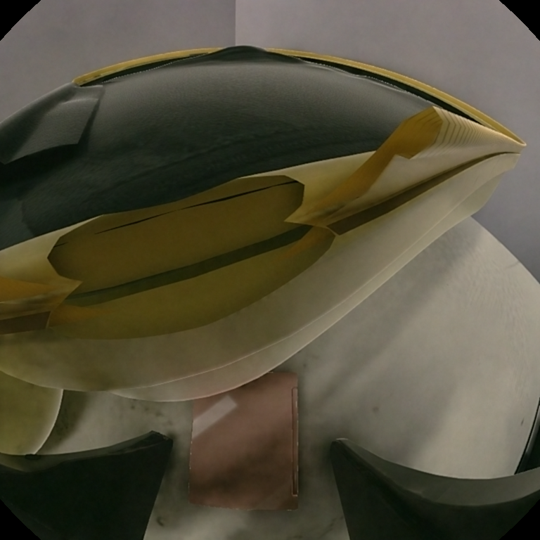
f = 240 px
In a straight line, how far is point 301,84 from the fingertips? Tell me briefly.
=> My estimate: 21.4 centimeters.
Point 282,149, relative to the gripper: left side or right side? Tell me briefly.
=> Hmm, right.
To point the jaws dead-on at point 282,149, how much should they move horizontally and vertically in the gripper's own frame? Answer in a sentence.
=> It's 1.4 centimeters right and 11.7 centimeters up in the gripper's frame.
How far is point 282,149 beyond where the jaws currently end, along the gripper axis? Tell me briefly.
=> Close to 1.0 centimeters.
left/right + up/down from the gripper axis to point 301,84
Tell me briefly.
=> Shift 3.3 centimeters right and 18.1 centimeters up.
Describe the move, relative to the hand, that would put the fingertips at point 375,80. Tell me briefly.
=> I'd say 14.3 centimeters right, 25.5 centimeters up and 23.0 centimeters forward.
